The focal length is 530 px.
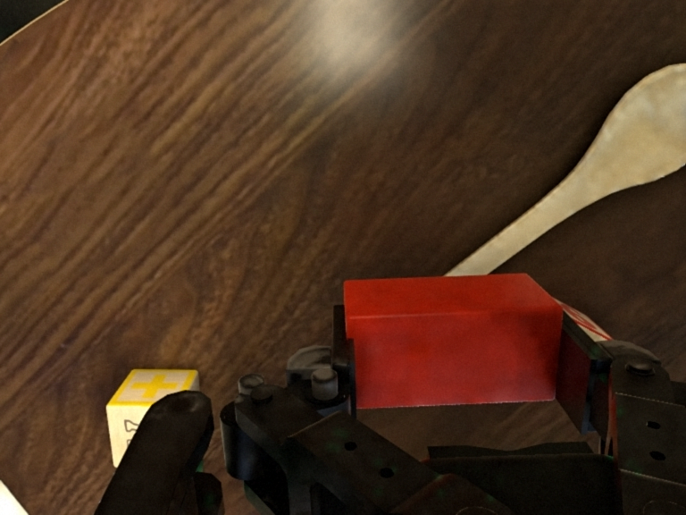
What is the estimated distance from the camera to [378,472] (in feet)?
0.284

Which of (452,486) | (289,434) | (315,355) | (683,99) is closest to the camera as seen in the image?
(452,486)

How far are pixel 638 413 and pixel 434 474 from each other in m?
0.043

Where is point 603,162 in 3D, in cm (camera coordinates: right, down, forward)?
(10.0, -3.7, 20.4)

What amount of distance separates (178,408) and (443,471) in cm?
5.6

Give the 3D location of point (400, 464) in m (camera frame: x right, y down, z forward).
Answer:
(0.010, 0.034, 0.088)

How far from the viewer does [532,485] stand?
91 mm

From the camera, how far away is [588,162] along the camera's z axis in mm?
202

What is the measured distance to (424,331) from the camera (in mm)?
145

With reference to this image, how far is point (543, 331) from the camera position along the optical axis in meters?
0.145

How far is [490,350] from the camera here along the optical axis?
0.482 ft

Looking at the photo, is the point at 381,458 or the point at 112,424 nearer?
the point at 381,458

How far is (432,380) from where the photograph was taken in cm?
14.9

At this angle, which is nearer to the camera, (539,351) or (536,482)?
(536,482)

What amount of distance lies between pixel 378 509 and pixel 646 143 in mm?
187

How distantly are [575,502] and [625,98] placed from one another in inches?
6.27

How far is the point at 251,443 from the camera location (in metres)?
0.117
